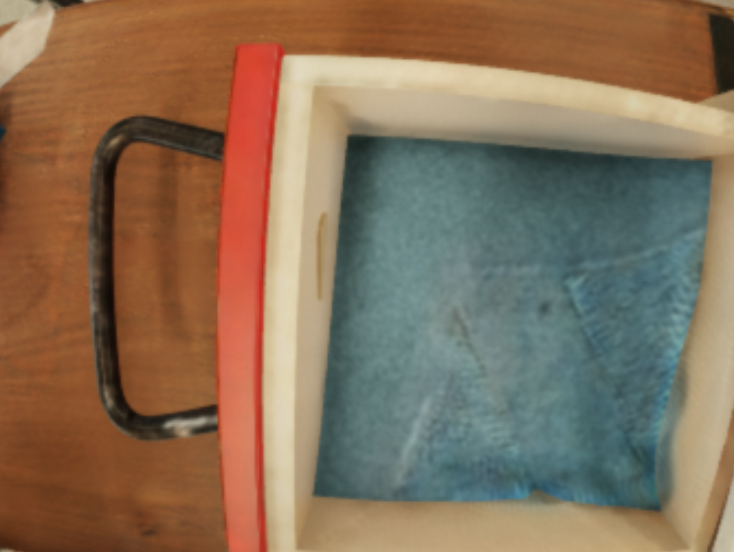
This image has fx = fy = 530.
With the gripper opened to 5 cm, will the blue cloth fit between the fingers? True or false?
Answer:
false
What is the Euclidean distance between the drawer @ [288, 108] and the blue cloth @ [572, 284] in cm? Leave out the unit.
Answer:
9.1
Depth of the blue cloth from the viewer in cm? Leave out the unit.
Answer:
14.6
